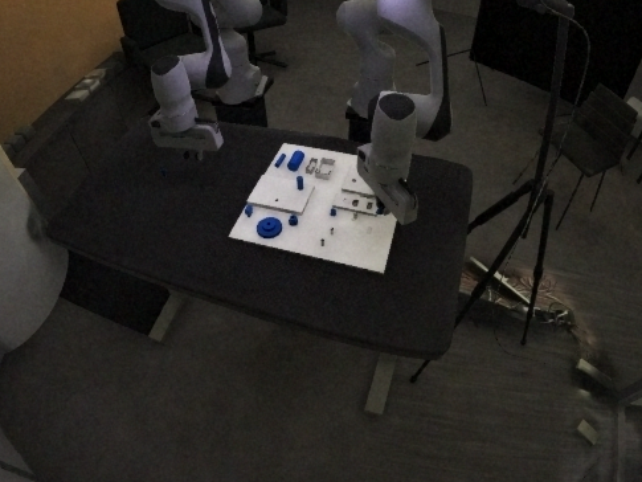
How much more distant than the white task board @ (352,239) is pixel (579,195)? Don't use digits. four feet
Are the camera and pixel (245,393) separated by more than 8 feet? nope
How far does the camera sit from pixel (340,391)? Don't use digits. five feet
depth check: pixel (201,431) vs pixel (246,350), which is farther pixel (246,350)
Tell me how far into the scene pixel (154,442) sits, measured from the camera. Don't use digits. four feet
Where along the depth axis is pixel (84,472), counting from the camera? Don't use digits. four feet
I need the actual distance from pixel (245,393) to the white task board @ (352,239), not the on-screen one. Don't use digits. three feet
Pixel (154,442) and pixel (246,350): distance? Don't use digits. two feet
